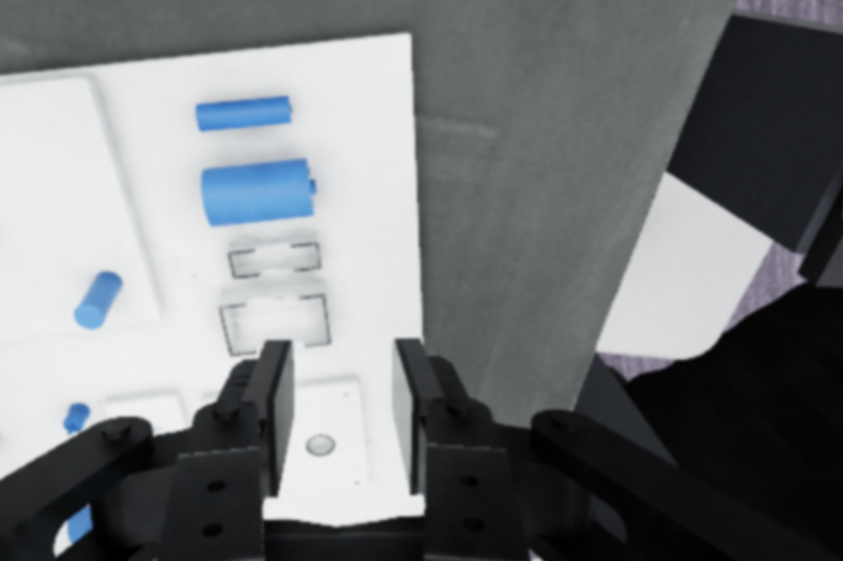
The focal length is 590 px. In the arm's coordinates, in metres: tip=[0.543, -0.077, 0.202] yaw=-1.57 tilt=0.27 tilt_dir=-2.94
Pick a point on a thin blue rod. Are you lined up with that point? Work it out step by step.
Thin blue rod: pixel (262, 109)
Spot straight below the gripper: (319, 137)
Offset right in the image ~ -0.030 m
Offset up in the image ~ 0.020 m
Image right, in the arm's axes = (cos(yaw), sin(yaw)) = (cos(-1.57), sin(-1.57)) = (0.001, -1.000)
Image up, in the arm's axes = (-sin(yaw), cos(yaw)) = (1.000, 0.001)
Move = offset right * image right + offset up * image up = -0.030 * (0.001, -1.000) + 0.020 * (1.000, 0.001) = (0.020, 0.030) m
Goal = tip + move = (0.543, -0.077) + (0.020, 0.030) = (0.563, -0.047) m
Length of the move = sqrt(0.020**2 + 0.030**2) = 0.036 m
Lined up (within 0.02 m)? 0.036 >= 0.02, so no
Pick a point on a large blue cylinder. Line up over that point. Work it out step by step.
Large blue cylinder: pixel (255, 198)
Spot straight below the gripper: (319, 137)
Offset right in the image ~ -0.036 m
Offset up in the image ~ -0.023 m
Image right, in the arm's axes = (cos(yaw), sin(yaw)) = (cos(-1.57), sin(-1.57)) = (0.001, -1.000)
Image up, in the arm's axes = (-sin(yaw), cos(yaw)) = (1.000, 0.001)
Move = offset right * image right + offset up * image up = -0.036 * (0.001, -1.000) + (-0.023) * (1.000, 0.001) = (-0.023, 0.036) m
Goal = tip + move = (0.543, -0.077) + (-0.023, 0.036) = (0.520, -0.041) m
Length of the move = sqrt((-0.023)**2 + 0.036**2) = 0.043 m
Already lined up (within 0.02 m)? 0.043 >= 0.02, so no
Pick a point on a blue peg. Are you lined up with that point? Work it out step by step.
Blue peg: pixel (90, 314)
Spot straight below the gripper: (319, 137)
Offset right in the image ~ -0.128 m
Offset up in the image ~ -0.080 m
Image right, in the arm's axes = (cos(yaw), sin(yaw)) = (cos(-1.57), sin(-1.57)) = (0.001, -1.000)
Image up, in the arm's axes = (-sin(yaw), cos(yaw)) = (1.000, 0.001)
Move = offset right * image right + offset up * image up = -0.128 * (0.001, -1.000) + (-0.080) * (1.000, 0.001) = (-0.080, 0.128) m
Goal = tip + move = (0.543, -0.077) + (-0.080, 0.128) = (0.463, 0.051) m
Length of the move = sqrt((-0.080)**2 + 0.128**2) = 0.151 m
Lined up (within 0.02 m)? 0.151 >= 0.02, so no
